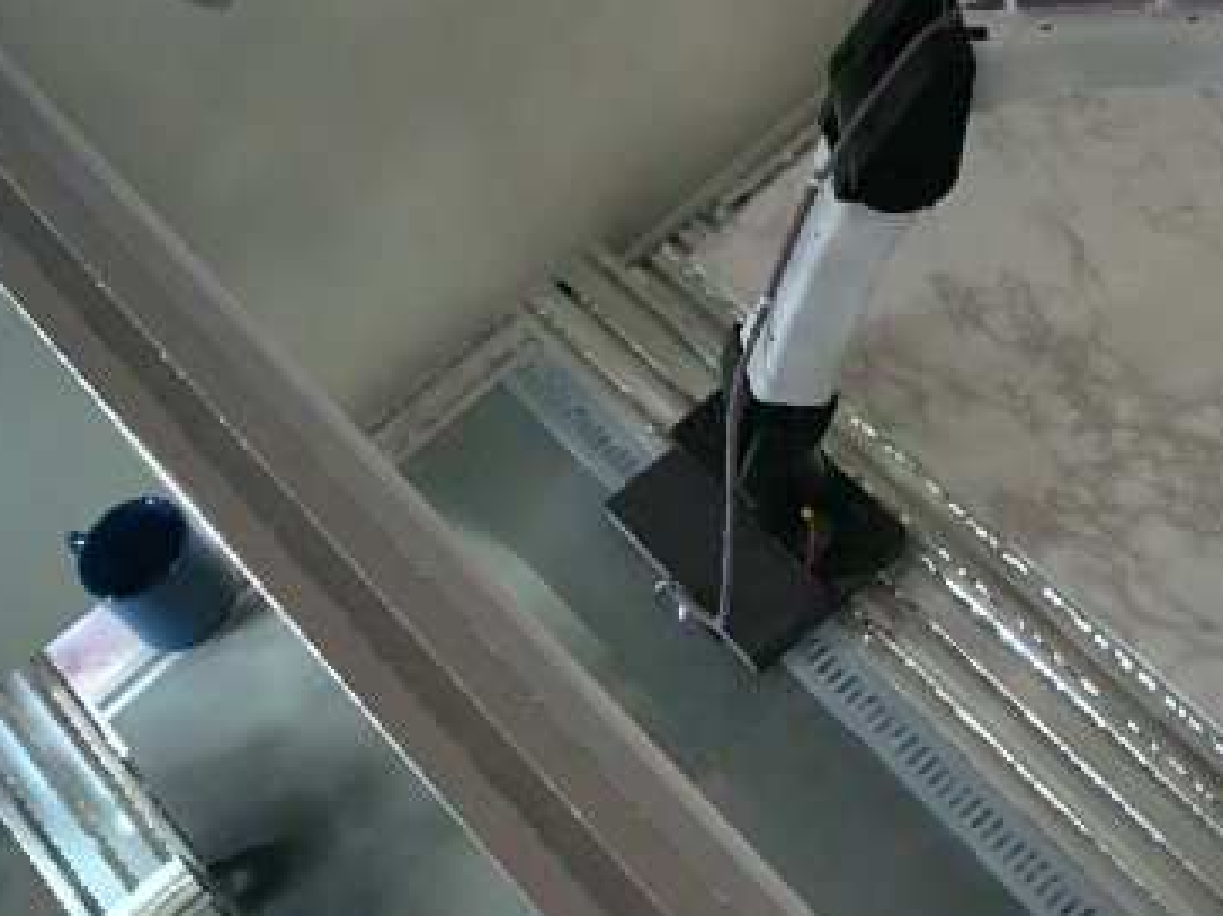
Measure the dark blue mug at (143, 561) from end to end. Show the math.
True span ≈ 11.7 cm
Edges: (99, 517), (215, 633)
Span in the image = √((215 - 99)² + (633 - 517)²) = 164 px
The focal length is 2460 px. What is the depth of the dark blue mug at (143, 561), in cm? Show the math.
Depth = focal length × true span / span in the image = 2460 × 11.7 / 164 = 175.5 cm
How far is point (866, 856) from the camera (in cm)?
161.0
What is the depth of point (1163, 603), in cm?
165.5
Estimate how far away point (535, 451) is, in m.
1.83
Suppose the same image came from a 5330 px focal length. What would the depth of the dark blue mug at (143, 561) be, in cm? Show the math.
Depth = focal length × true span / span in the image = 5330 × 11.7 / 164 = 380.2 cm
